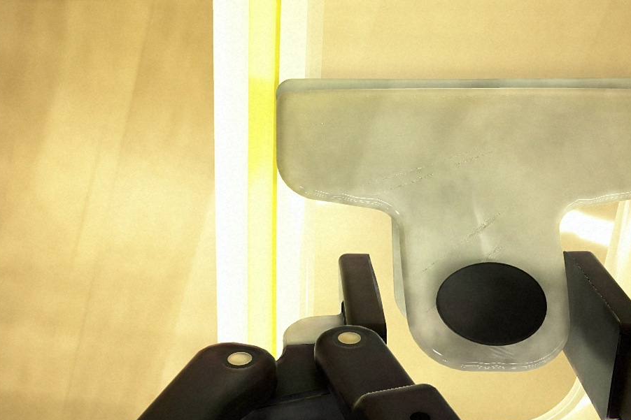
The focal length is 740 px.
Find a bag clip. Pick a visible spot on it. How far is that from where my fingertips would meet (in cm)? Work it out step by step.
Where the fingertips would meet: pixel (461, 286), depth ≈ 17.4 cm
Bag clip: pixel (494, 266), depth ≈ 15.7 cm
Ahead = object depth − fingertip depth = 15.7 − 17.4 = -1.7 cm
Right of the fingertips ≈ 0.4 cm
Down from the fingertips ≈ -0.6 cm
Total distance = √(ahead² + right² + down²) = √((-1.7)² + 0.4² + (-0.6)²) = 1.8 cm
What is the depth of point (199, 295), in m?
0.210
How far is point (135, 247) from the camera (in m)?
0.204
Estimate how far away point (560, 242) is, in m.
0.162
